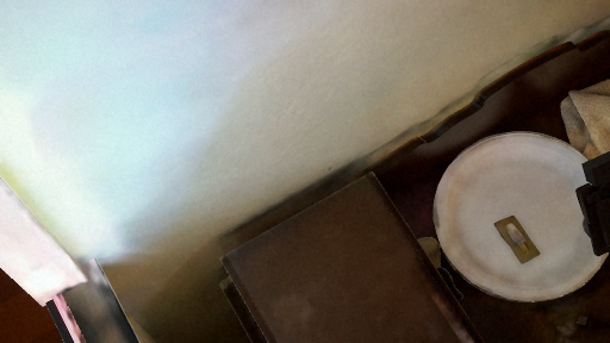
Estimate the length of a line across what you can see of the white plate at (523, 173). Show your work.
Real size ≈ 25.1 cm
Edges: (498, 135), (534, 299)
Apparent size = √((534 - 498)² + (299 - 135)²) = 168 px
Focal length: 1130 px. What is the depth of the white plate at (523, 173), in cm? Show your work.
Distance from the camera = focal length · real size / apparent size = 1130 · 25.1 / 168 = 168.8 cm
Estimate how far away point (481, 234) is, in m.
1.641
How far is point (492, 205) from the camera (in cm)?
165.7
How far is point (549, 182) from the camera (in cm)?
166.4
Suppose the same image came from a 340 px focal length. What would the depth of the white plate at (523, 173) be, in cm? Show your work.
Distance from the camera = focal length · real size / apparent size = 340 · 25.1 / 168 = 50.8 cm
